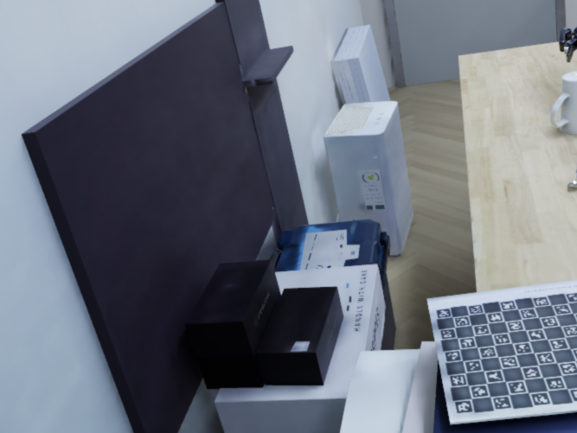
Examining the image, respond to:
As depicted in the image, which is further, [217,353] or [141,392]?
[217,353]

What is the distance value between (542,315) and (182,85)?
830mm

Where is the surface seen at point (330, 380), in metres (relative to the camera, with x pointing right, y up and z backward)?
(0.074, -0.288, -1.236)

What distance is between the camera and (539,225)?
4.250ft

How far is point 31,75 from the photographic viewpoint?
3.080ft

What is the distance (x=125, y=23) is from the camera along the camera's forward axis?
47.86 inches

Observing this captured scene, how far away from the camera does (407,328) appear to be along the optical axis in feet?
7.266

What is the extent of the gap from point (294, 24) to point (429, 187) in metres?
1.003

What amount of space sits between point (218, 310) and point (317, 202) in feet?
4.396

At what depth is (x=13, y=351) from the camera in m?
0.852

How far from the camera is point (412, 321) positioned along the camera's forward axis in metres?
2.246

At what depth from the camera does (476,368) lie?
2.626 ft

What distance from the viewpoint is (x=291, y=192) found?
2.106 m

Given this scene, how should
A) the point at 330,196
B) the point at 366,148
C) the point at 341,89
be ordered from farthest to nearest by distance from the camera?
the point at 341,89 > the point at 330,196 > the point at 366,148

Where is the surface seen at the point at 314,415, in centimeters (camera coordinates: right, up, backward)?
(4.5, -34.4, -122.1)

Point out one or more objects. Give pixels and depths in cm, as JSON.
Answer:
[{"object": "tall white box", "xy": [355, 145], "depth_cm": 242.7}, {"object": "black box", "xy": [312, 335], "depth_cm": 124.0}]

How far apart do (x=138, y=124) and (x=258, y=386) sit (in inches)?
19.89

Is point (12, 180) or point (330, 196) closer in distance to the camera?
point (12, 180)
